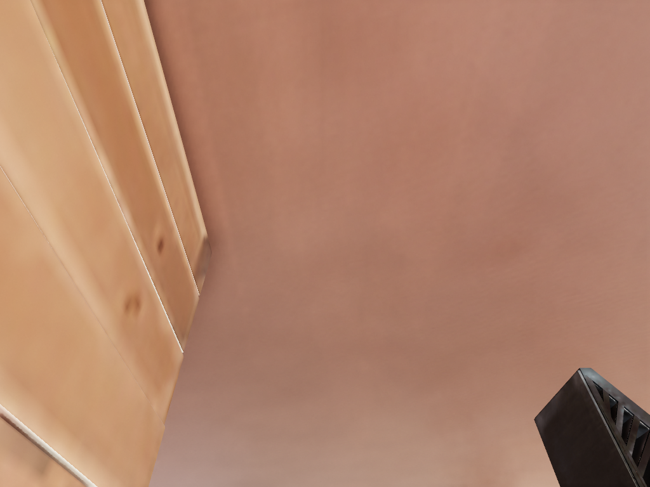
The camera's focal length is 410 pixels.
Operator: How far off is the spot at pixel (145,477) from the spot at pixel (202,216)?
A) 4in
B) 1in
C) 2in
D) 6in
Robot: C
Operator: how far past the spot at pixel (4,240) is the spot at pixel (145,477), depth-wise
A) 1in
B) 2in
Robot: A
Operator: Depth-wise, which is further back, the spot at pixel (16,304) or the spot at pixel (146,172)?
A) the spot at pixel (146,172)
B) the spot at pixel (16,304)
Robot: A
